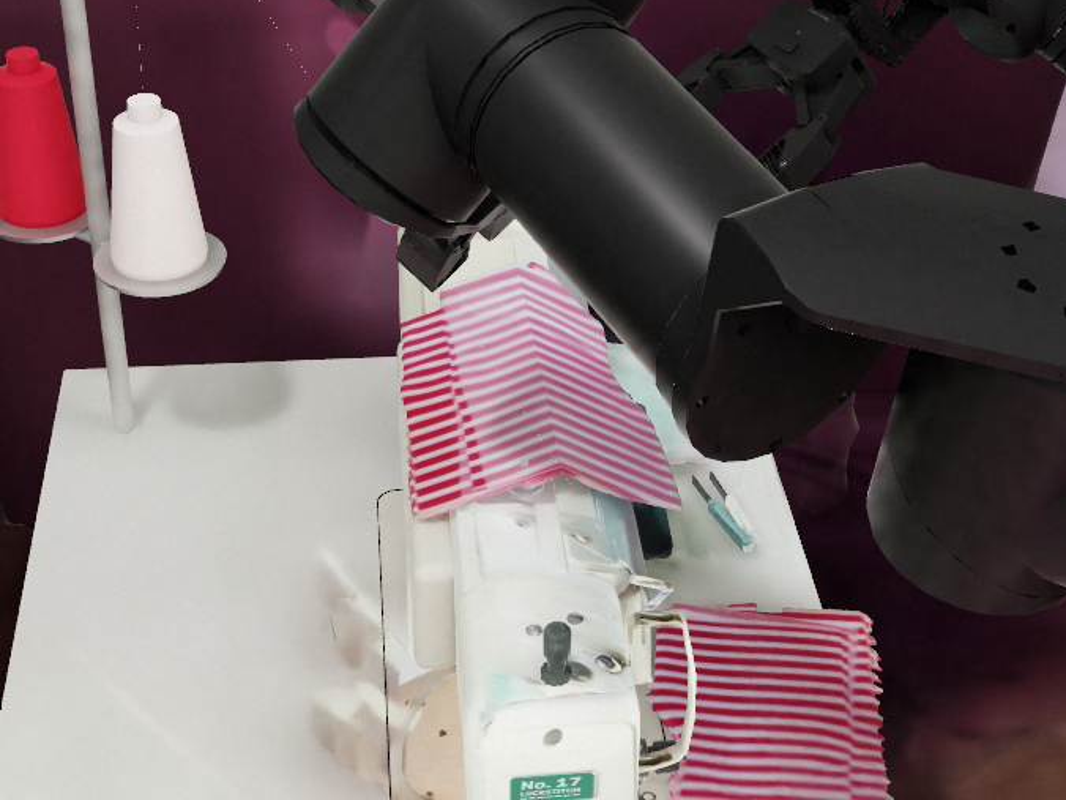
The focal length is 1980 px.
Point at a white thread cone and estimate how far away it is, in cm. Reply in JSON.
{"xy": [155, 212], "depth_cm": 136.6}
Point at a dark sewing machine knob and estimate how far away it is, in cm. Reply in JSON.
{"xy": [552, 652], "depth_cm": 98.0}
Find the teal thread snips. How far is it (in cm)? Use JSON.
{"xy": [740, 529], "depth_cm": 144.6}
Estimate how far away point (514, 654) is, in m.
1.01
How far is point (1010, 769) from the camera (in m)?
2.13
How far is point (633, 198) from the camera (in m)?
0.64
